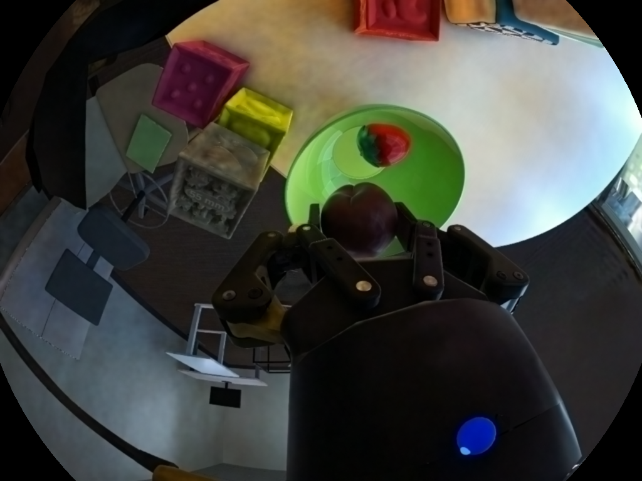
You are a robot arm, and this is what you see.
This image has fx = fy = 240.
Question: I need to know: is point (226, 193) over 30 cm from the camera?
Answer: No

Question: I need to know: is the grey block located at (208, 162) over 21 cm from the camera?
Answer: No

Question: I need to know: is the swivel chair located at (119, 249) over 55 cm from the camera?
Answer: Yes

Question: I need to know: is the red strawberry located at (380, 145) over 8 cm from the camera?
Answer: Yes

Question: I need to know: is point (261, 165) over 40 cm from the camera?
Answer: No

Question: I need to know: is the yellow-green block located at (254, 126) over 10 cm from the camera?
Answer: Yes

